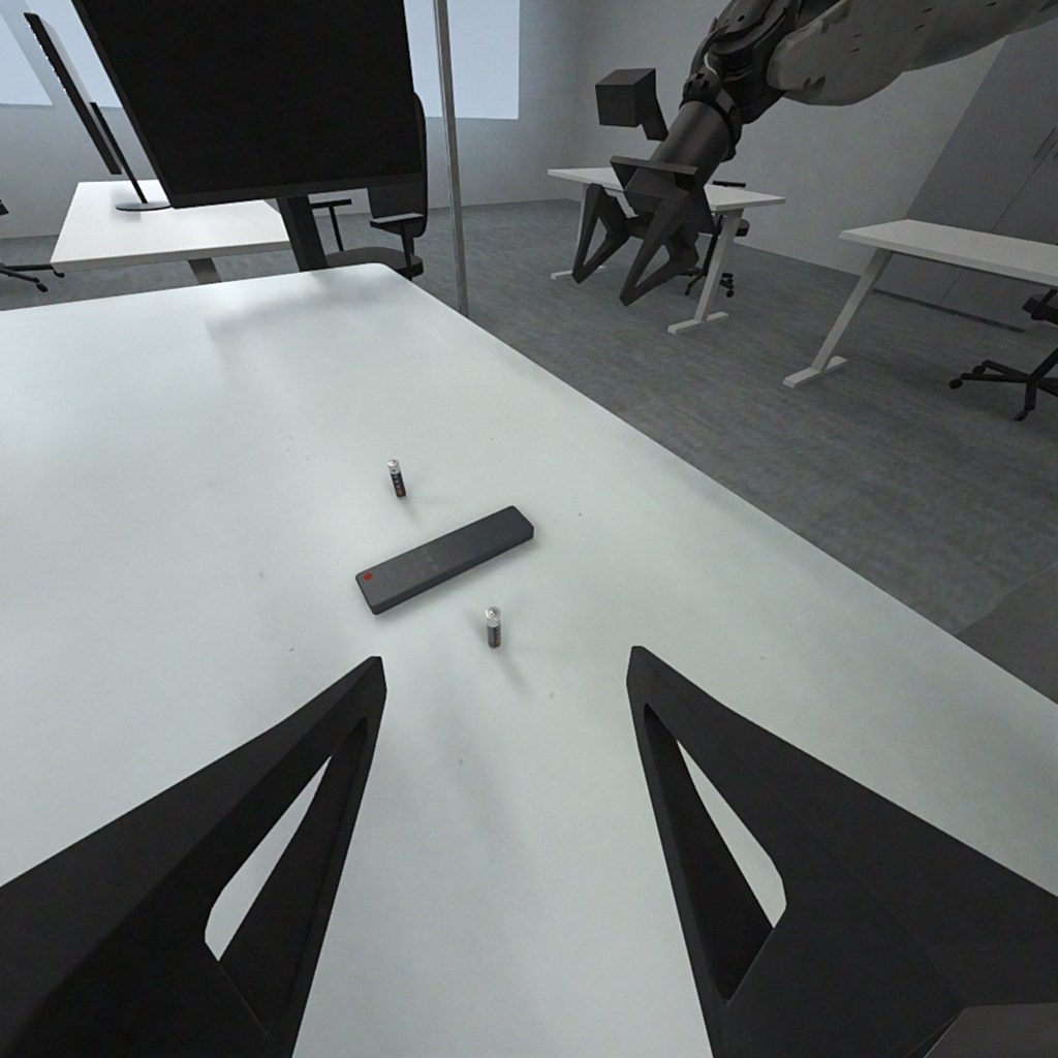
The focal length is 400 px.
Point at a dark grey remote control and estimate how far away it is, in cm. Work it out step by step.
Pixel: (380, 580)
Endpoints: (363, 596), (523, 516)
Size in the image = √((523 - 363)² + (596 - 516)²) = 179 px
Real size ≈ 15.0 cm
Depth = focal length · real size / size in the image = 400 · 15.0 / 179 = 33.5 cm
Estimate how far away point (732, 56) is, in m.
0.330
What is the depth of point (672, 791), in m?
0.088
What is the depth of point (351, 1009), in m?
0.176
